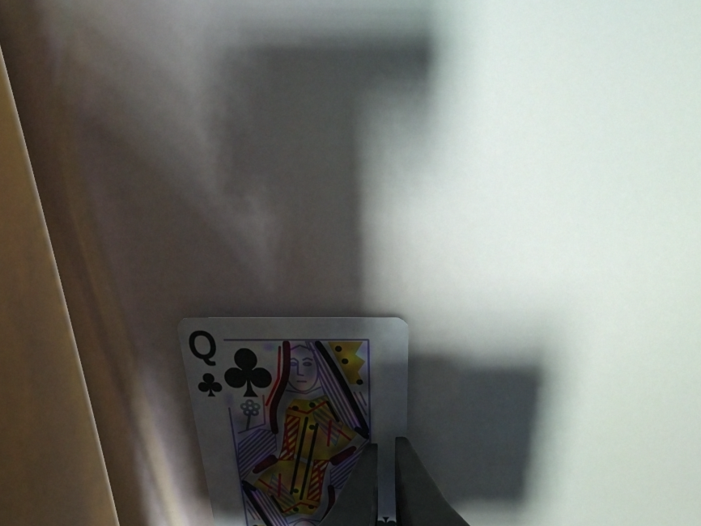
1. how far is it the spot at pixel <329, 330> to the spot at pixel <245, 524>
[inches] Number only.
2.7
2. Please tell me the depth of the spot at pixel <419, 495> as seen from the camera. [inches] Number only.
2.6
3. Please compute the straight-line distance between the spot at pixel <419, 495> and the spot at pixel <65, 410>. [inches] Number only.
3.0
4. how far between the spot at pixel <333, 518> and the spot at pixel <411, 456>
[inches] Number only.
1.0
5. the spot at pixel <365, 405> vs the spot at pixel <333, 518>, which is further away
spot at pixel <365, 405>
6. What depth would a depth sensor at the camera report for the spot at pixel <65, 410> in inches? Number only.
3.3
